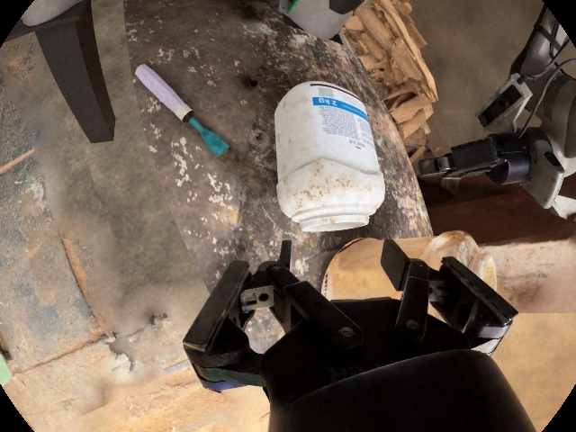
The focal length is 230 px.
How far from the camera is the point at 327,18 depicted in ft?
1.208

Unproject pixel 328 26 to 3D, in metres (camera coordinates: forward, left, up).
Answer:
(0.393, -0.093, 0.432)

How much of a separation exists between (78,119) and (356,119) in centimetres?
88.5

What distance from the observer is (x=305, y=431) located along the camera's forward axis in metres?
0.032

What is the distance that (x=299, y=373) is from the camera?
0.197ft

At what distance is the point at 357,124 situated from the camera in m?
0.250

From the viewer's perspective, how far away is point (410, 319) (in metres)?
0.071

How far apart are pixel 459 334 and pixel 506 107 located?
1.084 ft

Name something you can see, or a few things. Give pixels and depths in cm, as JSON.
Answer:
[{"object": "putty knife", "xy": [236, 160], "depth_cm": 28.1}, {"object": "white plastic jar", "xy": [322, 196], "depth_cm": 22.1}]

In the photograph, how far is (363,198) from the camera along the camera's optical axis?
0.224 m

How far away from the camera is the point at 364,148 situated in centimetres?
24.6

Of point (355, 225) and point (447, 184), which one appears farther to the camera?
point (447, 184)

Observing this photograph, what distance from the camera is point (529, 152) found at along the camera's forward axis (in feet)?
0.595

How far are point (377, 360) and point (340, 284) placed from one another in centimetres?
24.5

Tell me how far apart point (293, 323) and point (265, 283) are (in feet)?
0.085

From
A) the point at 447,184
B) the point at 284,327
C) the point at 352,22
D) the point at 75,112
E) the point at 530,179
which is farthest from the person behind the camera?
the point at 447,184

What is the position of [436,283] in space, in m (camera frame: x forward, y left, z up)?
(0.108, -0.084, -0.039)

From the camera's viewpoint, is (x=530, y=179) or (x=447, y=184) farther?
(x=447, y=184)
